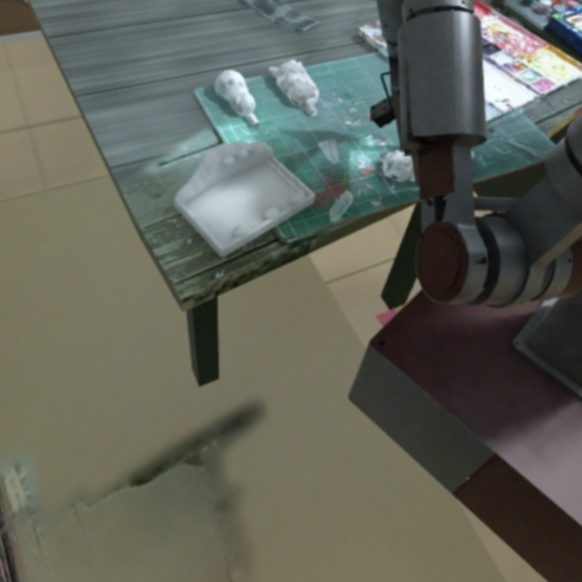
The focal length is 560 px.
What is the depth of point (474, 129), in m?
0.46
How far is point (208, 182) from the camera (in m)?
0.67
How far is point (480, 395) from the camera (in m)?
1.03
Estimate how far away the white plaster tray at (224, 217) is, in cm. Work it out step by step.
Actual size ≈ 11.9 cm
Opposite edges: (204, 156), (270, 228)
Apparent size = sqrt((270 - 204)^2 + (228 - 156)^2) = 98 px
Distance from the camera = focal length * actual size / apparent size = 560 * 11.9 / 98 = 68.0 cm
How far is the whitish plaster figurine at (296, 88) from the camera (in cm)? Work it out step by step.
Actual size ≈ 4.2 cm
Opposite edges: (287, 95), (310, 78)
Apparent size = sqrt((310 - 287)^2 + (95 - 78)^2) = 29 px
Distance from the camera = focal length * actual size / apparent size = 560 * 4.2 / 29 = 81.1 cm
